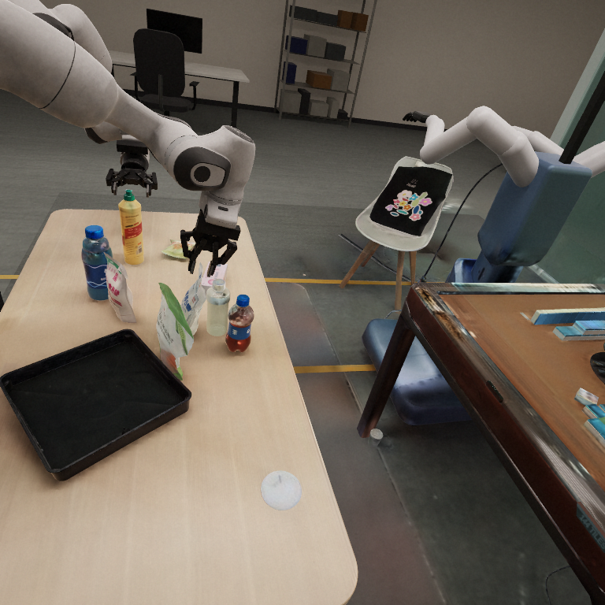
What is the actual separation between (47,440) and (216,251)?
0.504 m

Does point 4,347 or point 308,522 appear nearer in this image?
point 308,522

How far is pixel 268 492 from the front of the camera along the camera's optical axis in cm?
74.8

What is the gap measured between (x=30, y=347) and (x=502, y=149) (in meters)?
1.496

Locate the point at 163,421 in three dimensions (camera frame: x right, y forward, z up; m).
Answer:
(-0.280, 0.823, -0.240)

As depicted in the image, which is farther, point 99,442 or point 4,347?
point 4,347

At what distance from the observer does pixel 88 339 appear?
3.238 ft

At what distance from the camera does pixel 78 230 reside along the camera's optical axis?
4.563 ft

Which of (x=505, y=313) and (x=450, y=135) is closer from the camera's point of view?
(x=505, y=313)

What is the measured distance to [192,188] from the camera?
0.798 meters

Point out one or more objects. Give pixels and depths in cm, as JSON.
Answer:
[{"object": "white round disc", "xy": [285, 485], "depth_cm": 76.4}, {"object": "dark drink bottle", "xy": [241, 324], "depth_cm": 97.0}, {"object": "black tray", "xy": [76, 416], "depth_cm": 80.9}, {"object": "yellow bottle", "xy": [128, 223], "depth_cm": 119.0}]

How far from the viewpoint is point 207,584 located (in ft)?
2.029

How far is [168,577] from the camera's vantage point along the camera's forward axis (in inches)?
24.30

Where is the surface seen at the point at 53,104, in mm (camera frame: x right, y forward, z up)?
(-358, 587, 285)

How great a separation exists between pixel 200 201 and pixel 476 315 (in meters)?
0.918

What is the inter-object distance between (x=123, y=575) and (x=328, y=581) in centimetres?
31.3

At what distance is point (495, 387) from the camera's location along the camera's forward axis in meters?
1.016

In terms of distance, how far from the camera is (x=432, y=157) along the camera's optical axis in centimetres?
154.0
